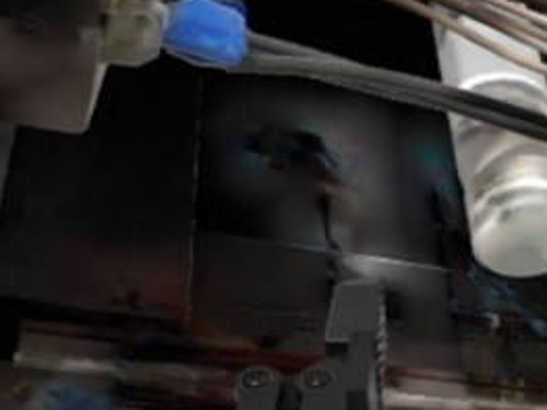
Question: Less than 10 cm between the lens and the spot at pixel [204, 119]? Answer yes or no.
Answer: No

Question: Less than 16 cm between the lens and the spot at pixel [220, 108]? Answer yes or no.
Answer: No

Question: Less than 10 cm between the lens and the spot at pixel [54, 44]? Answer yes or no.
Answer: No

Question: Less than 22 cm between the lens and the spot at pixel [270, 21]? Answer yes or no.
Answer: No

